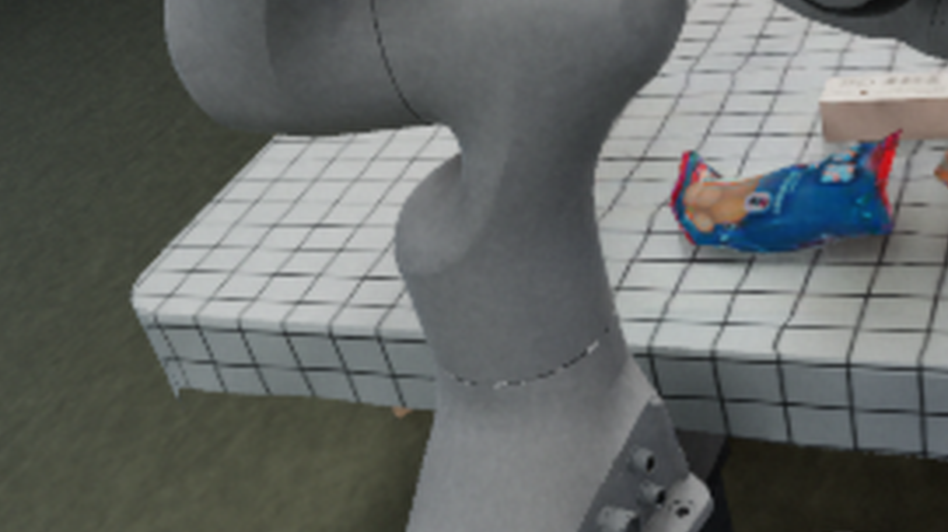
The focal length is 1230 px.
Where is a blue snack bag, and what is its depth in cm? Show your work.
Location: (750, 204)
Endpoints: (672, 208), (884, 187)
Size in pixels = sqrt((884 - 672)^2 + (208 - 187)^2) = 213 px
True size: about 16.6 cm
Distance from the camera = focal length * true size / size in pixels = 1230 * 16.6 / 213 = 95.9 cm
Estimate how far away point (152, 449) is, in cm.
217.2
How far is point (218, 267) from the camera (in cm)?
113.7
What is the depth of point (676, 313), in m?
0.926
